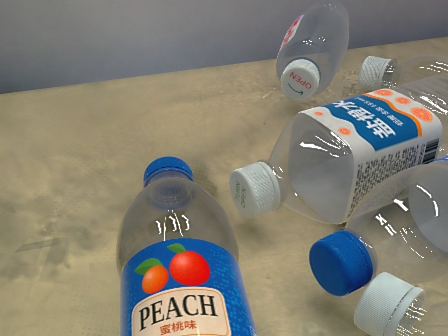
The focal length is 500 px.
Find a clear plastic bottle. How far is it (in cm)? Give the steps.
Pixel: (314, 41)
Opposite edges: (287, 31), (343, 57)
Apparent size = √((343 − 287)² + (57 − 31)²) = 62 px
Actual size ≈ 5.8 cm
Distance = focal length × actual size / apparent size = 500 × 5.8 / 62 = 46.8 cm
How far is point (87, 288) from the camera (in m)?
0.277
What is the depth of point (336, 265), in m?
0.239
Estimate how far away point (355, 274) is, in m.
0.237
